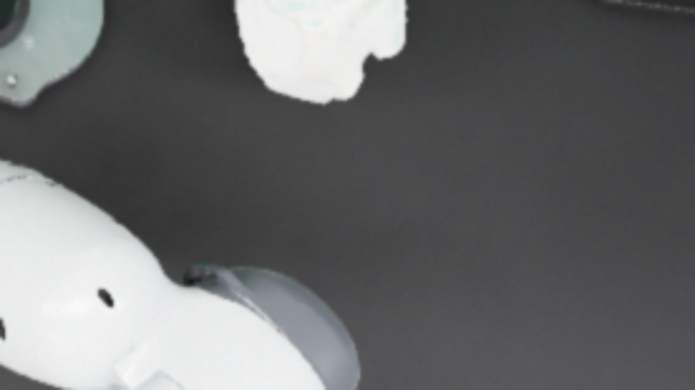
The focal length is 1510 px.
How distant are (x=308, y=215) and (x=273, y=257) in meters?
0.056

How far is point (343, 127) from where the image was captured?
1.521m

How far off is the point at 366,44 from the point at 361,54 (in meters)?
0.010

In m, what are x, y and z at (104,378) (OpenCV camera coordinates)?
(-0.133, 0.102, 0.828)

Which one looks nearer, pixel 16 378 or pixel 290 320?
pixel 290 320

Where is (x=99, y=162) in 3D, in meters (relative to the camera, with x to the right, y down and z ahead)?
(-0.240, -0.031, 1.451)

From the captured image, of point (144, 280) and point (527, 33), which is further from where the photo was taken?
point (527, 33)

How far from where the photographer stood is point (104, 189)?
4.747 feet

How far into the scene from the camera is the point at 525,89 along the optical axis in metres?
1.578

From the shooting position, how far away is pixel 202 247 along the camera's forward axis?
4.791 ft

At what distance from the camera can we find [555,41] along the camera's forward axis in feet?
5.242

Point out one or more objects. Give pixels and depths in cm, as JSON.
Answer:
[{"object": "white cloth", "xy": [326, 11], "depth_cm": 131.7}]

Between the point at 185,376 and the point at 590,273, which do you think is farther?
the point at 590,273

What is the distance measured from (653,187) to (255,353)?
0.838m

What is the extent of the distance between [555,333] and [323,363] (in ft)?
2.334

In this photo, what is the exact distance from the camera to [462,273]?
1.521m

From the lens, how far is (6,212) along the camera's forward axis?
0.839 m

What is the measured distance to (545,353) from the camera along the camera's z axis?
1.526 metres
